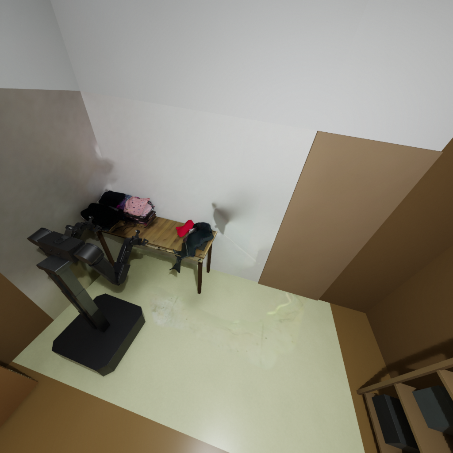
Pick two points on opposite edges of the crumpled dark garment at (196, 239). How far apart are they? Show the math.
True span ≈ 39.7 cm
Edges: (187, 249), (210, 226)
Span in the image = √((210 − 187)² + (249 − 226)²) = 33 px
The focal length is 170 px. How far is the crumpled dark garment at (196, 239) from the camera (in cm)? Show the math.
Depth = focal length × true span ÷ span in the image = 170 × 39.7 ÷ 33 = 204.5 cm
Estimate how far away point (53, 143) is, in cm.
159.3
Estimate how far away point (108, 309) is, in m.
1.928
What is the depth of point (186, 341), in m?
1.979
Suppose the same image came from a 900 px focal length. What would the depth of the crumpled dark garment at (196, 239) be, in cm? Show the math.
Depth = focal length × true span ÷ span in the image = 900 × 39.7 ÷ 33 = 1082.7 cm
